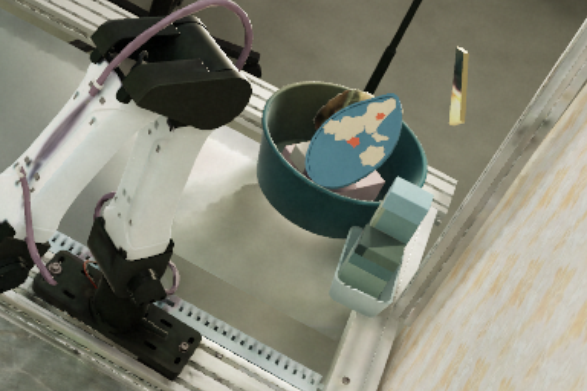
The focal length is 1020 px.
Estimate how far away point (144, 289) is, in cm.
107.6
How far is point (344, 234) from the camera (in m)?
1.40
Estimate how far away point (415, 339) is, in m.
1.22
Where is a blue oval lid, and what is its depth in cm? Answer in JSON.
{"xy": [329, 159], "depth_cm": 134.3}
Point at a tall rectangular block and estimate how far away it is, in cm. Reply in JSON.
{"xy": [393, 220], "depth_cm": 128.9}
